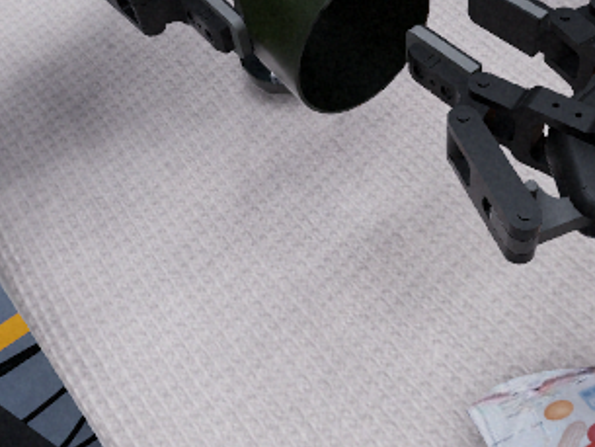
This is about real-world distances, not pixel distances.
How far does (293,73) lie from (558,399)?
233mm

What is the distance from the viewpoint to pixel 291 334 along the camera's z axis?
0.480 meters

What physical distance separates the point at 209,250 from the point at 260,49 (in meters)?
0.219

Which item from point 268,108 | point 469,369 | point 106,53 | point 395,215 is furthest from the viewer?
point 106,53

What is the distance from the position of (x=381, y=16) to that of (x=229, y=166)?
0.754ft

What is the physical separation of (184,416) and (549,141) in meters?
0.285

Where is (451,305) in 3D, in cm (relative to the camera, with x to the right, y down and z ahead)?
(9.7, 5.1, 47.5)

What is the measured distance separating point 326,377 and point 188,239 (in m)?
0.141

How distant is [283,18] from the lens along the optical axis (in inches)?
12.00

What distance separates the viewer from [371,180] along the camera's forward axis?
534mm

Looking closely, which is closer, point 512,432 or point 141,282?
point 512,432

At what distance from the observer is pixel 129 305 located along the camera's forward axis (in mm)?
509

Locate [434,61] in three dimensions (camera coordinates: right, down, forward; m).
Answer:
(0.056, -0.066, 0.303)

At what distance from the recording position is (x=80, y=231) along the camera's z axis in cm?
54.6

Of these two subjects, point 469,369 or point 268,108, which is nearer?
point 469,369

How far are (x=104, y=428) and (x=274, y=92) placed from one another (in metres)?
0.267

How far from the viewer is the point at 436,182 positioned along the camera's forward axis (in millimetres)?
525

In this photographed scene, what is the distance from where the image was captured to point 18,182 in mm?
579

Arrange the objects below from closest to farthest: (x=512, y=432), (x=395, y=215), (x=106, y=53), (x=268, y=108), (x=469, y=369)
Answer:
(x=512, y=432)
(x=469, y=369)
(x=395, y=215)
(x=268, y=108)
(x=106, y=53)

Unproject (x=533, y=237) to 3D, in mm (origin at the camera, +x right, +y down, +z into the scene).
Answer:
(81, 5, 255)

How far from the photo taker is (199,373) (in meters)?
0.476

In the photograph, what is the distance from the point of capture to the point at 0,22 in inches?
26.85
